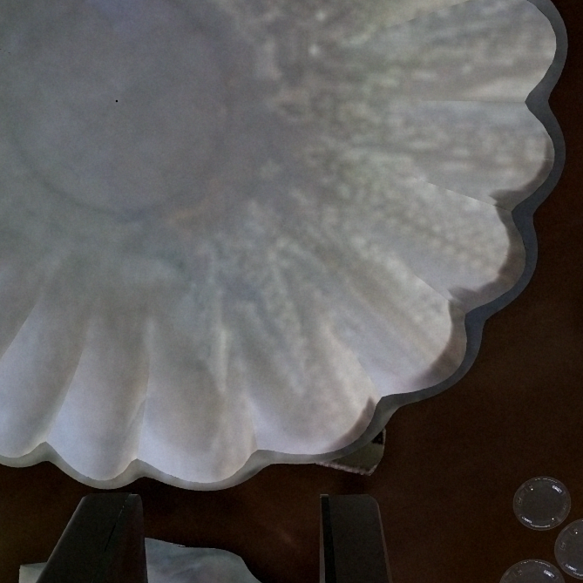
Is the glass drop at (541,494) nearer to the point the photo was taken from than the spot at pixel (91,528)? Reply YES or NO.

NO

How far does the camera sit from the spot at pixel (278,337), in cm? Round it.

approx. 17 cm

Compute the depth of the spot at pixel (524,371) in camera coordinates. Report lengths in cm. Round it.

approx. 21 cm

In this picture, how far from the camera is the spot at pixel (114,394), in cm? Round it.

approx. 16 cm

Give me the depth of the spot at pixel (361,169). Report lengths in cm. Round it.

approx. 17 cm

